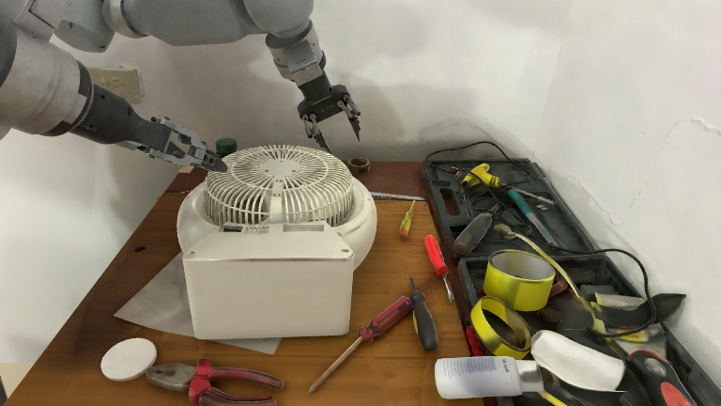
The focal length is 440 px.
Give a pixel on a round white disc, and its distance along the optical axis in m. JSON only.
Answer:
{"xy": [129, 351], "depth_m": 0.501}

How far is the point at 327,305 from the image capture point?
51.0cm

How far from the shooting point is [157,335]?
20.93 inches

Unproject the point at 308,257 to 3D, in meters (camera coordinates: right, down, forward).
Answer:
(-0.056, 0.058, 0.474)

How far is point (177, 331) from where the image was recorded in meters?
0.537

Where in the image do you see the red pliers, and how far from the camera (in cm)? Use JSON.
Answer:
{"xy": [180, 382], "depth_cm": 46.2}

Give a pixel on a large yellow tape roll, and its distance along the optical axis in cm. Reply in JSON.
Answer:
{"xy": [511, 265], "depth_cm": 64.6}

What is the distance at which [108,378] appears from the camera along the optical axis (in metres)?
0.477

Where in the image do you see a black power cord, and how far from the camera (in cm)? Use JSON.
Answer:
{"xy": [604, 335], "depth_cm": 52.9}

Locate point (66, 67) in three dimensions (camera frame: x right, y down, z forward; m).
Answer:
(-0.228, -0.105, 0.341)

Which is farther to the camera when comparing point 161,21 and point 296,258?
point 161,21

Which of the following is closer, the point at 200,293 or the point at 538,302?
the point at 200,293

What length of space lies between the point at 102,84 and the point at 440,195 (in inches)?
28.60

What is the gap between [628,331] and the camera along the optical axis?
52.4 cm

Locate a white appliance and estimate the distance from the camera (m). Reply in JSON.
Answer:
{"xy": [276, 287], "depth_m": 0.488}

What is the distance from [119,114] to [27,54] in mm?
95

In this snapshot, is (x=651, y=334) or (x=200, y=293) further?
(x=651, y=334)

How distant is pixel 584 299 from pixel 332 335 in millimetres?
363

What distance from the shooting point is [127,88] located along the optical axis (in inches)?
36.14

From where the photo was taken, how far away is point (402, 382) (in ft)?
1.604

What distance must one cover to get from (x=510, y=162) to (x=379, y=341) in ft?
1.895

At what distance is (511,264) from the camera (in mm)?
645
